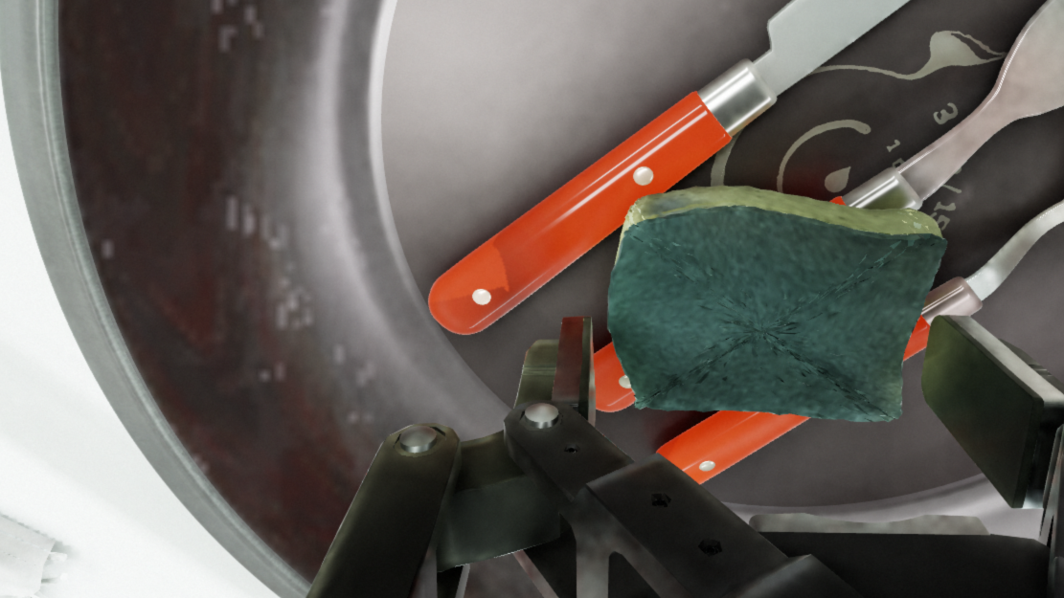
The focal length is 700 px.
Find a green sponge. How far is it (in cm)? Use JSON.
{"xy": [725, 255], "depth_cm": 14.7}
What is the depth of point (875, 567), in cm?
8.4
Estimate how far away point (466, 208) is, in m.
0.174
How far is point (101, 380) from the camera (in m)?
0.132
